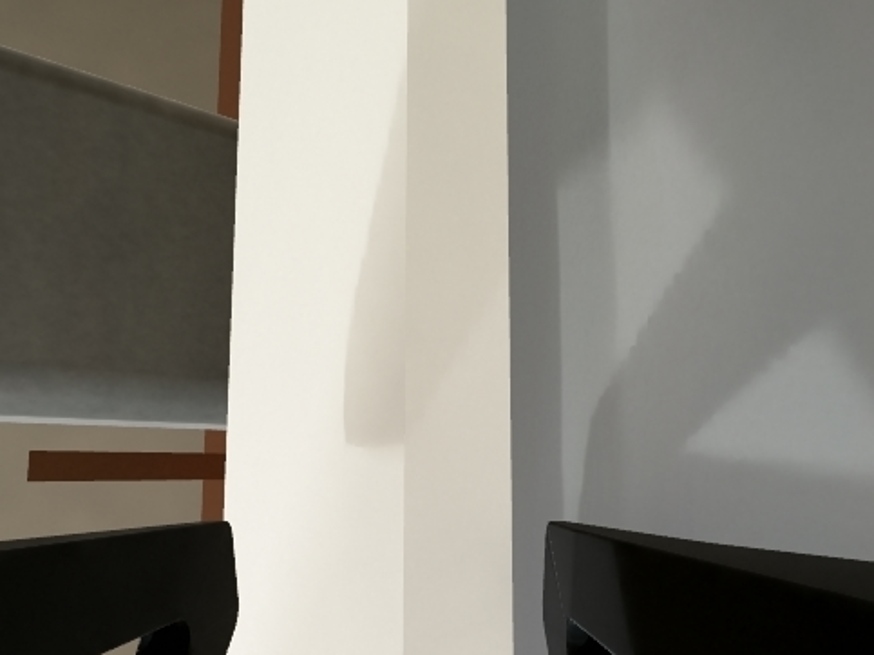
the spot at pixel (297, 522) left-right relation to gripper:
left
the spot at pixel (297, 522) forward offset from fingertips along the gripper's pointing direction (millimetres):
35
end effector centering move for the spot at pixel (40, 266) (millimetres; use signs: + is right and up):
[-170, +40]
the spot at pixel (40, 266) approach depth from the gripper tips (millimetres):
193
